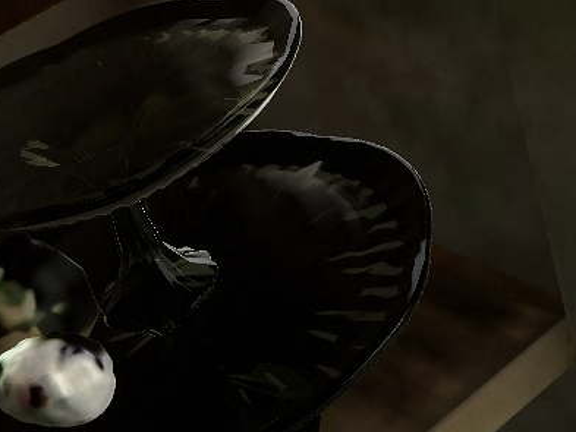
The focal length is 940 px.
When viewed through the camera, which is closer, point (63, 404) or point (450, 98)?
point (63, 404)

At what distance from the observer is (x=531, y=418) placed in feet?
2.360

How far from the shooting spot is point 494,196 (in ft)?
1.959

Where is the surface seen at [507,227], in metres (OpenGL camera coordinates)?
(0.137, -0.007, -0.605)

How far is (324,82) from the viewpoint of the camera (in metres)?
0.683

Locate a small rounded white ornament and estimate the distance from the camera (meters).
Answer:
[87,384], 0.432 meters

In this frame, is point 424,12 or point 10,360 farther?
point 424,12

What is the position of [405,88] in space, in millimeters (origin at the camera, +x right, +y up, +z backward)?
(74, 81, -607)

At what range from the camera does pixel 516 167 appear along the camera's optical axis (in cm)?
56.3

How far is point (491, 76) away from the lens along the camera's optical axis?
1.754ft

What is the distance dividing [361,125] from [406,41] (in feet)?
0.354

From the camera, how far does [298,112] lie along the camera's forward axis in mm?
741

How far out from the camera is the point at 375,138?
0.670 metres

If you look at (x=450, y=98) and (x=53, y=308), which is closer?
(x=53, y=308)

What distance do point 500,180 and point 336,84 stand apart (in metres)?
0.148

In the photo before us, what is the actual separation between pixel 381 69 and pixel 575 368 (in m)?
0.233

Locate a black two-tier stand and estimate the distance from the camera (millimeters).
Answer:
(40, 109), 486 millimeters

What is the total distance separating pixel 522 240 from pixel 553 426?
176 mm

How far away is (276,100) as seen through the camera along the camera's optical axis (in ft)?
2.492
